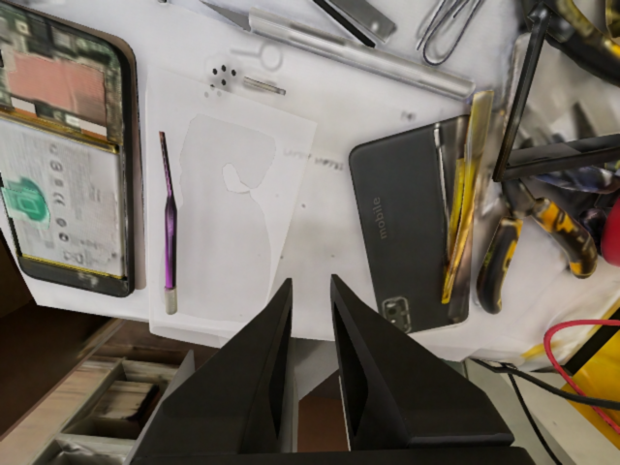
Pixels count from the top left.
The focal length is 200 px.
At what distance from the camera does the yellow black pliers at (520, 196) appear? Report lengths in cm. 12.6 cm.
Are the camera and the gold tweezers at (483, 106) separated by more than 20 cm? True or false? False.
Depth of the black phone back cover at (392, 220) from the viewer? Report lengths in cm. 13.5 cm.
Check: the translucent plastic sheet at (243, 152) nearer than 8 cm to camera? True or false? False.
